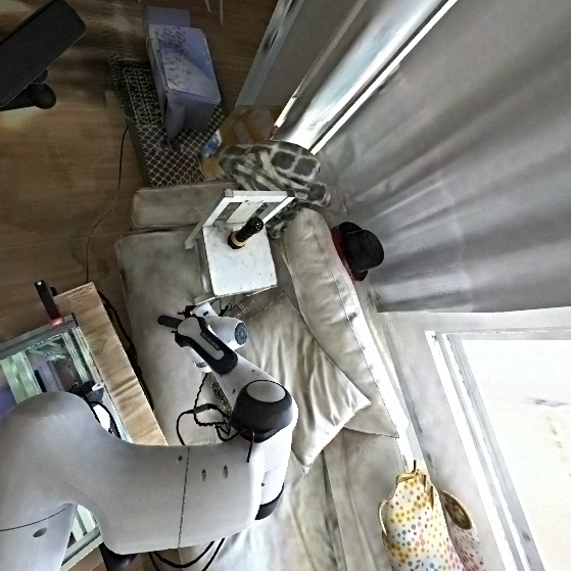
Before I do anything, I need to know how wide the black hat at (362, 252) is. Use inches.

~6 in

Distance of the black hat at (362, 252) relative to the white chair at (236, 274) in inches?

~20 in

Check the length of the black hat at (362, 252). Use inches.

~9 in

